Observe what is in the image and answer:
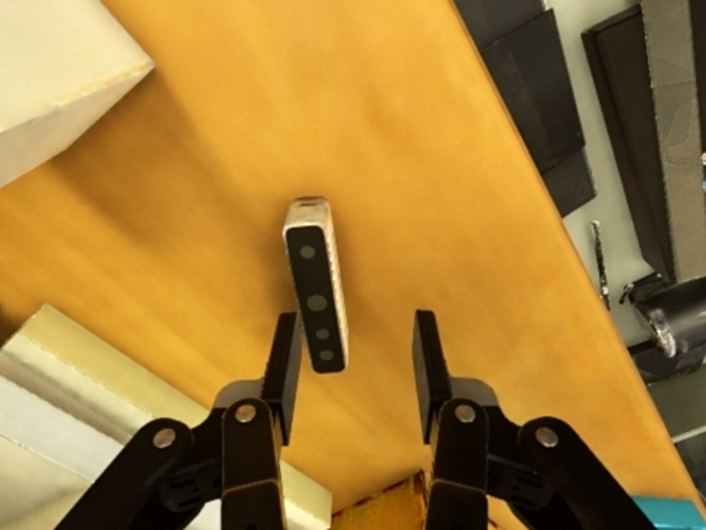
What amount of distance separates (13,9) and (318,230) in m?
0.107

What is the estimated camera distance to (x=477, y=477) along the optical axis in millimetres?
99

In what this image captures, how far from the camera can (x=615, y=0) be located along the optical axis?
0.288 meters

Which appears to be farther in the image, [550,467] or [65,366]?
[65,366]

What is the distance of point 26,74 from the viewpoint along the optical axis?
0.106 m

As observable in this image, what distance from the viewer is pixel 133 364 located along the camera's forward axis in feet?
0.791

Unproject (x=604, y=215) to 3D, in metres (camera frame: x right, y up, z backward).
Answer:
(0.212, 0.042, -0.373)

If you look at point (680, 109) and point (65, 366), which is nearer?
point (65, 366)

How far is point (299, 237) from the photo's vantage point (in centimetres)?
17.4

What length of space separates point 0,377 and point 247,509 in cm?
17.0

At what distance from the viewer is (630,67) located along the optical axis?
0.929 feet

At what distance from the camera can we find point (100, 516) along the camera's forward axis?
9.4cm

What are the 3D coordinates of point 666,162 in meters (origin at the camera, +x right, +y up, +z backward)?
(0.220, 0.072, -0.310)

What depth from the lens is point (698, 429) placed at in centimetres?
43.0

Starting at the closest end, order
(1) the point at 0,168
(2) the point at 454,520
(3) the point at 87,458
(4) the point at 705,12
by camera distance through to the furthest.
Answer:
(2) the point at 454,520, (1) the point at 0,168, (3) the point at 87,458, (4) the point at 705,12

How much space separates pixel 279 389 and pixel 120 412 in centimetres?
15.1

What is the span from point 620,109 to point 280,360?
0.292 metres
